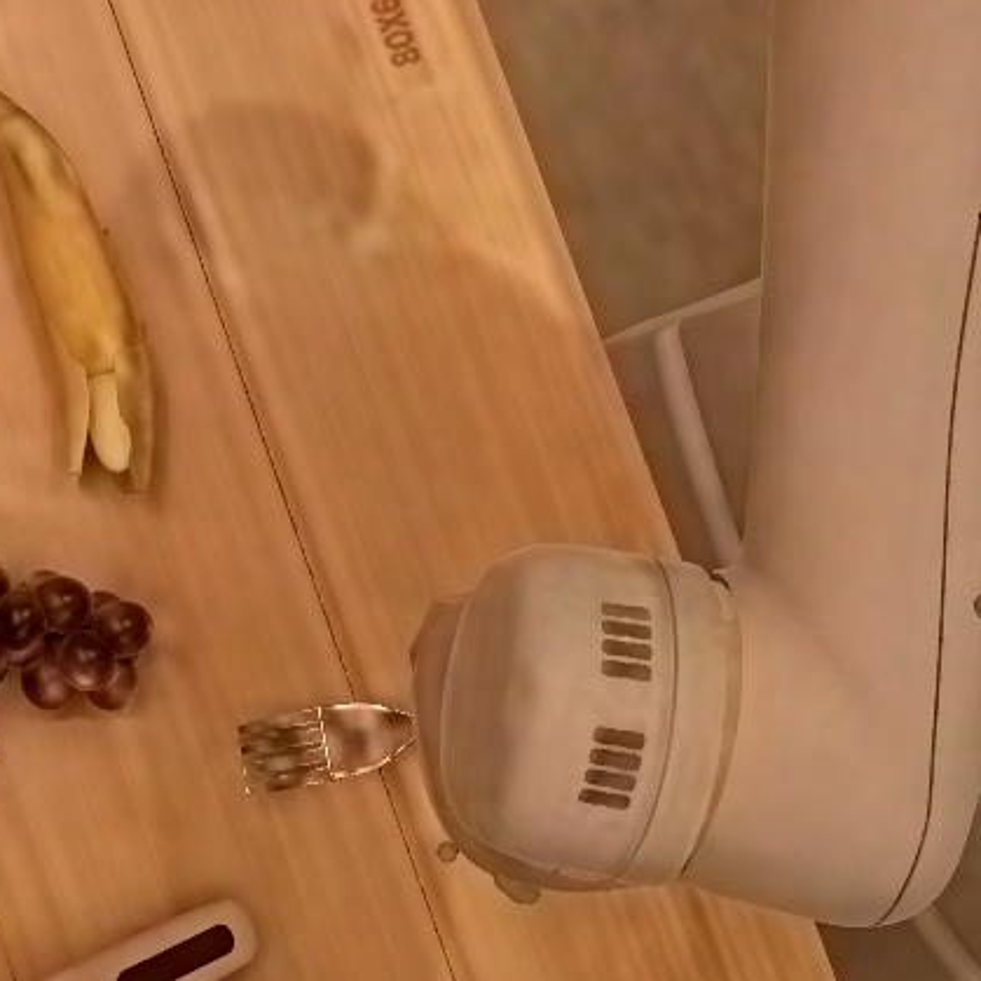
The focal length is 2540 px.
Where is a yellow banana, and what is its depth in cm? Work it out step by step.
Pixel: (47, 223)
Edges: (24, 110), (130, 493)
Span in pixels = sqrt((130 - 24)**2 + (493 - 110)**2) = 397 px
True span ~ 14.3 cm
Distance from the camera = focal length * true span / span in pixels = 2540 * 14.3 / 397 = 91.5 cm
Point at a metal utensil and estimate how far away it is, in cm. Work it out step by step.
Pixel: (357, 726)
Edges: (319, 707), (333, 781)
Span in pixels = sqrt((333 - 319)**2 + (781 - 707)**2) = 75 px
True span ~ 2.7 cm
Distance from the camera = focal length * true span / span in pixels = 2540 * 2.7 / 75 = 91.4 cm
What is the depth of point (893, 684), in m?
0.579
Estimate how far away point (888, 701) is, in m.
0.579
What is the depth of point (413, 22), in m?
1.000
